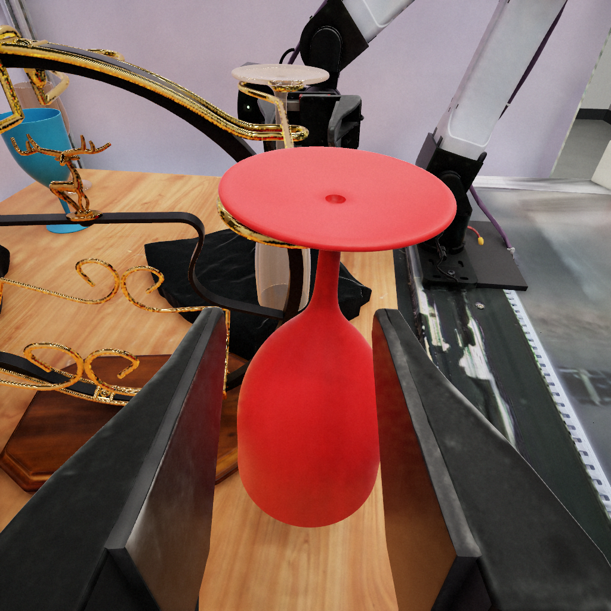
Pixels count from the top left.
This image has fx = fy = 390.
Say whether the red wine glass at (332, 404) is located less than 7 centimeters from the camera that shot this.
No.
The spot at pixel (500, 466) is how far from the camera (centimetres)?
7.3 centimeters.
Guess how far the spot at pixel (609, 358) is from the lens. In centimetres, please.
42.1 centimeters.
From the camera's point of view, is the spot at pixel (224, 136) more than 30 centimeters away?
No.
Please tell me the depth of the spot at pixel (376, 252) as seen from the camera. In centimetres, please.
58.6 centimeters.
